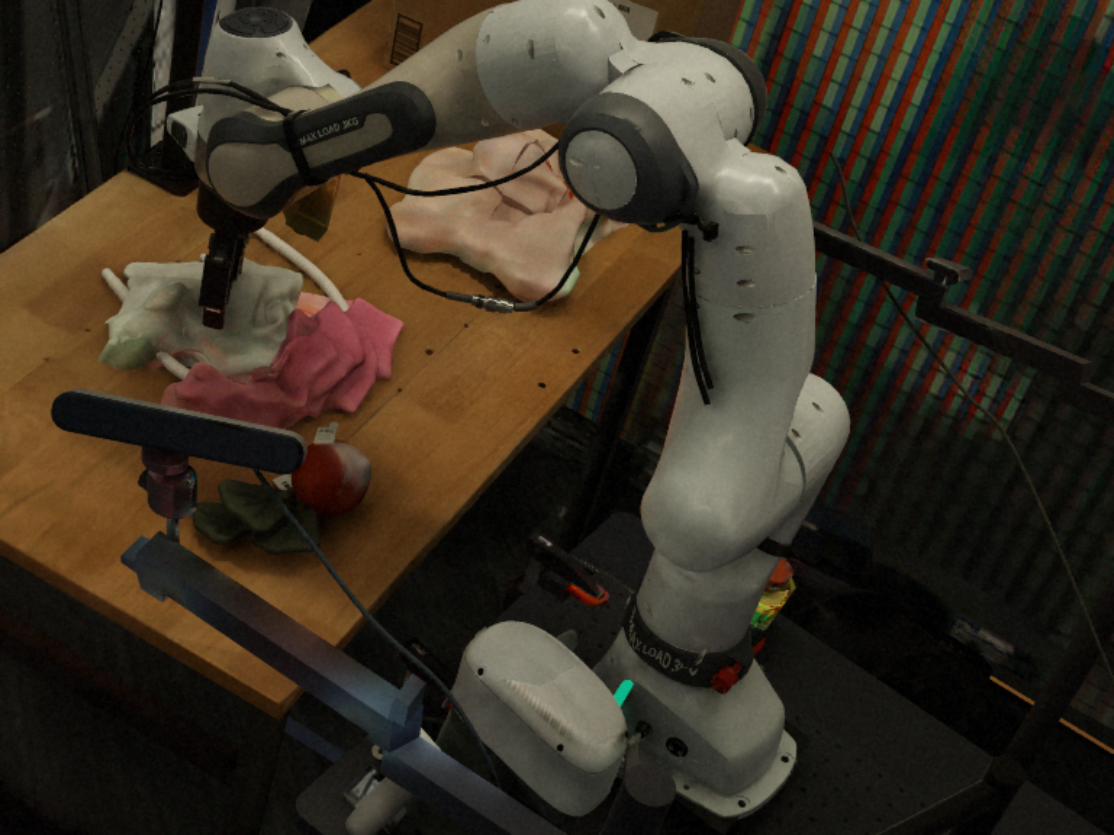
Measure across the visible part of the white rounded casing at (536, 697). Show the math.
True size ≈ 18.4 cm
Edges: (490, 627), (603, 800)
Size in pixels = sqrt((603 - 490)^2 + (800 - 627)^2) = 207 px
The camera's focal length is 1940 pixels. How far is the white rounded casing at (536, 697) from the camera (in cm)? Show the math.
Depth = focal length * true size / size in pixels = 1940 * 18.4 / 207 = 172.4 cm
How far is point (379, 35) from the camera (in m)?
2.629
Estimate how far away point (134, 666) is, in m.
2.868
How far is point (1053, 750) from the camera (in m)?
3.156
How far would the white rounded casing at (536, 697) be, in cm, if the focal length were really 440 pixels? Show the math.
Depth = focal length * true size / size in pixels = 440 * 18.4 / 207 = 39.1 cm
